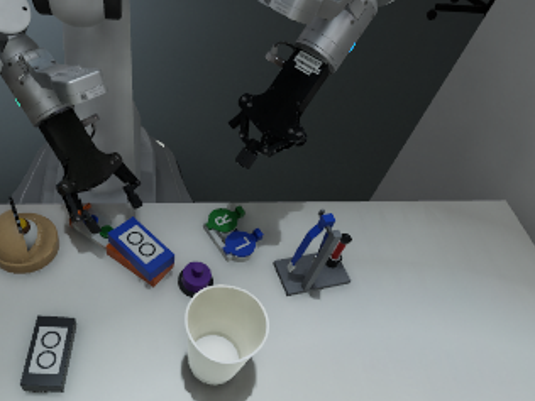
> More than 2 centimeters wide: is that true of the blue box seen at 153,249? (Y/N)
Y
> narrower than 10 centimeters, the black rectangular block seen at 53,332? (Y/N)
Y
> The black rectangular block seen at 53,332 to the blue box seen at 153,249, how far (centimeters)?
15.8
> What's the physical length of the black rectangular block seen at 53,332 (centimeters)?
8.7
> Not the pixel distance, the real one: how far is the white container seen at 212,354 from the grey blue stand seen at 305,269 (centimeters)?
18.9
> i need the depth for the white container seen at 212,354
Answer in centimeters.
55.8
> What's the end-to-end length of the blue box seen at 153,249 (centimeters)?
8.9
